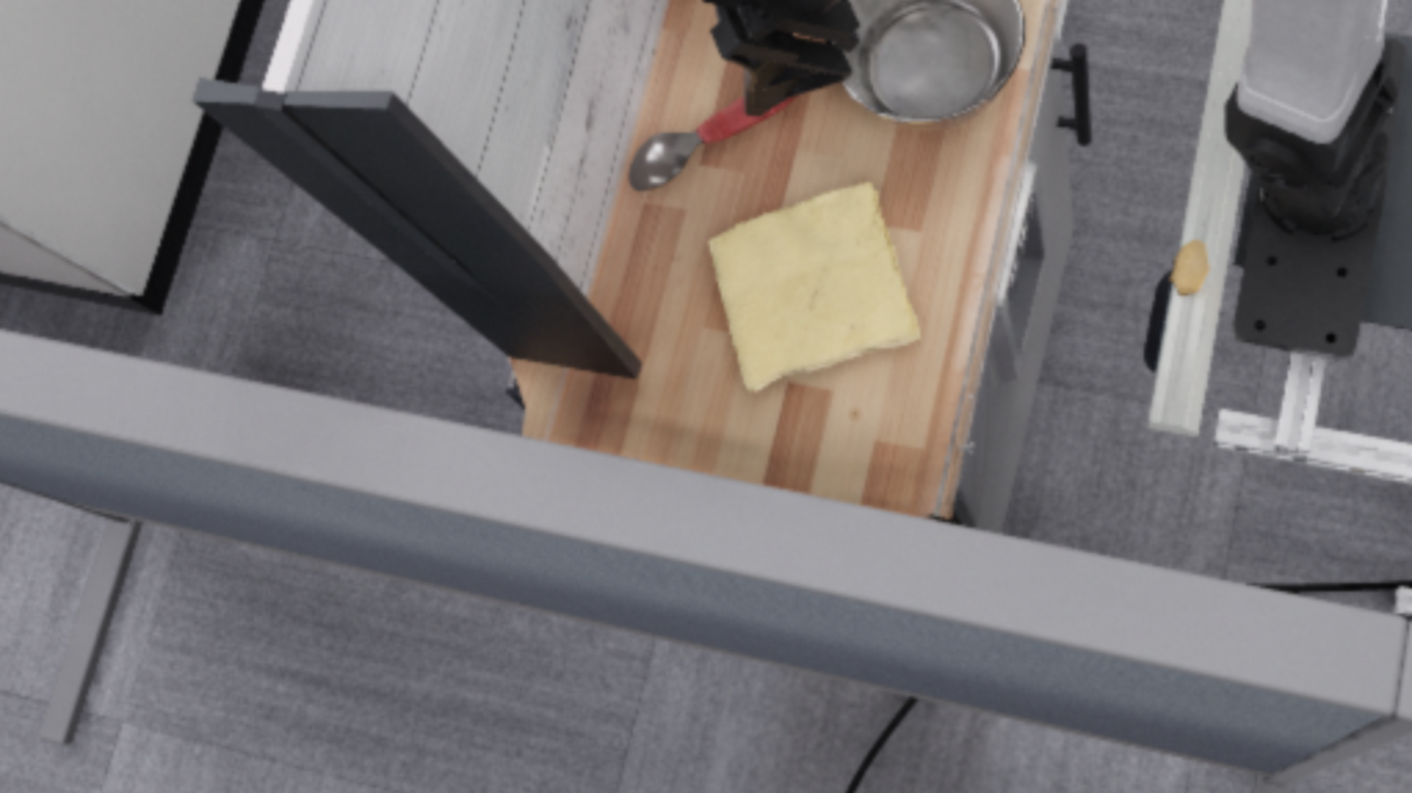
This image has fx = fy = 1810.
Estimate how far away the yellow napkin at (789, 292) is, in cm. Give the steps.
Physical size ≈ 10.9 cm
Edges: (726, 312), (895, 259)
Size in pixels = √((895 − 726)² + (312 − 259)²) = 177 px
Depth = focal length × physical size / size in pixels = 1810 × 10.9 / 177 = 111.5 cm
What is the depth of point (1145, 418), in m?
1.676
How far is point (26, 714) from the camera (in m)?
1.777
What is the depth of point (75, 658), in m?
1.765
